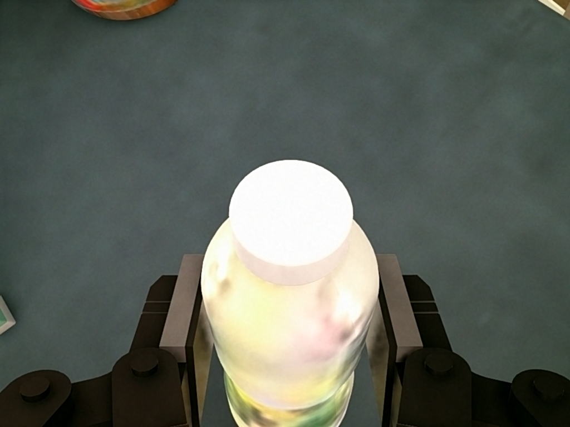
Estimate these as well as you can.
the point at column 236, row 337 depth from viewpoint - 13.2 cm
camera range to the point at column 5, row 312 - 30.6 cm
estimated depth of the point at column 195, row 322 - 13.5 cm
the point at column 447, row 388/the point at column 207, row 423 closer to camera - the point at column 447, row 388
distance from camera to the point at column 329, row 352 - 13.3 cm
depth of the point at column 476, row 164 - 30.0 cm
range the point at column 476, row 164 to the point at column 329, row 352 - 19.1 cm
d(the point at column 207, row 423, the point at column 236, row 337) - 17.1 cm
